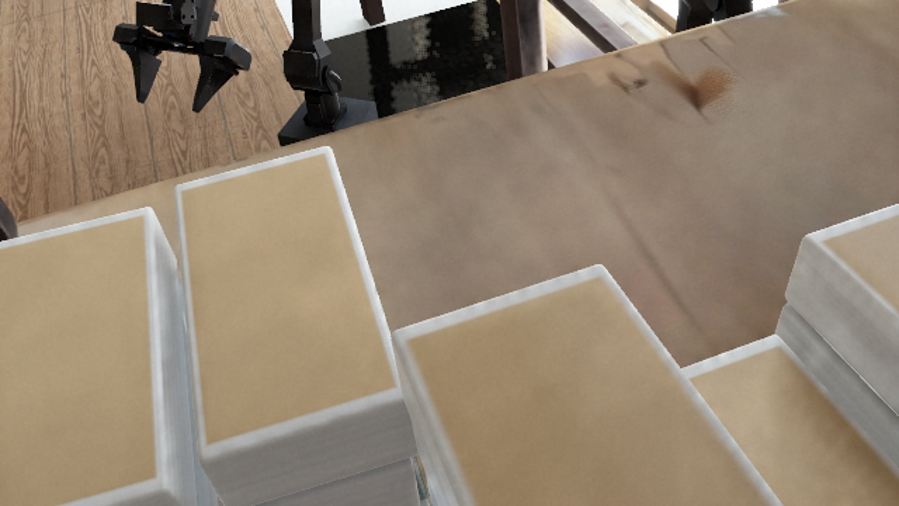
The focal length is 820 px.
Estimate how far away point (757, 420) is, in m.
0.37
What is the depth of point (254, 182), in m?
0.46
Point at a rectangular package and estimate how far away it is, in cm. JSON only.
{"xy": [257, 385], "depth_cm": 36.1}
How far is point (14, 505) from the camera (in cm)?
33.5
